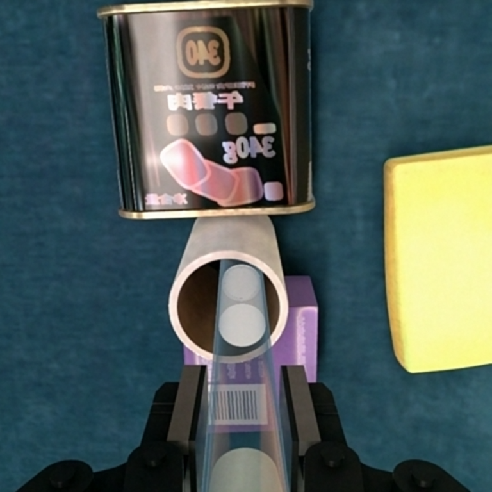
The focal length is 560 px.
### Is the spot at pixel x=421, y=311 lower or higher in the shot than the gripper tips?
The spot at pixel x=421, y=311 is higher in the shot.

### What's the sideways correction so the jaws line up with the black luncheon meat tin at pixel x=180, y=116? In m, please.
About 0.028 m left.

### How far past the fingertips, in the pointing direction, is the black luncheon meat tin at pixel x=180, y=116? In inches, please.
4.4 in or so.

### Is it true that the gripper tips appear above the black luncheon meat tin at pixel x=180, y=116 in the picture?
No.

